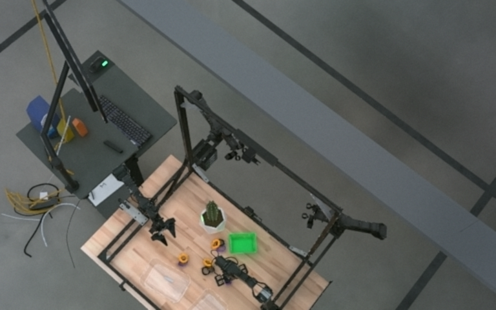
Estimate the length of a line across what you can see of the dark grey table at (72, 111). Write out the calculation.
Real size ~ 78.9 cm
Edges: (34, 154), (116, 65)
Size in pixels = sqrt((116 - 34)**2 + (154 - 65)**2) = 121 px
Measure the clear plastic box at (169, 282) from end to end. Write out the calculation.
Real size ~ 26.2 cm
Edges: (145, 269), (185, 291)
Size in pixels = sqrt((185 - 145)**2 + (291 - 269)**2) = 46 px
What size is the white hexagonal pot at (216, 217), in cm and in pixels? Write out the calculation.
Real size ~ 16.1 cm
Edges: (203, 210), (223, 229)
Size in pixels = sqrt((223 - 203)**2 + (229 - 210)**2) = 28 px
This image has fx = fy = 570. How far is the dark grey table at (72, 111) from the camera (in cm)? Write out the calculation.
Distance = focal length * real size / size in pixels = 570 * 78.9 / 121 = 371.7 cm
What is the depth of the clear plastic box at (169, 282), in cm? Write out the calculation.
Distance = focal length * real size / size in pixels = 570 * 26.2 / 46 = 324.7 cm
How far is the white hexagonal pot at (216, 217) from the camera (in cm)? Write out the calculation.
Distance = focal length * real size / size in pixels = 570 * 16.1 / 28 = 327.8 cm
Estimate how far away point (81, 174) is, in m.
3.331
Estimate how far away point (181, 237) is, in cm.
335.6
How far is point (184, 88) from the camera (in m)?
4.688
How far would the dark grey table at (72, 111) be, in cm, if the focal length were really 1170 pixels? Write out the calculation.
Distance = focal length * real size / size in pixels = 1170 * 78.9 / 121 = 762.9 cm
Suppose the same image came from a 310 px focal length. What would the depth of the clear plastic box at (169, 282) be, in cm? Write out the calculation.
Distance = focal length * real size / size in pixels = 310 * 26.2 / 46 = 176.6 cm
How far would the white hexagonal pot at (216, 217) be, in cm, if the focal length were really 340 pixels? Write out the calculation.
Distance = focal length * real size / size in pixels = 340 * 16.1 / 28 = 195.5 cm
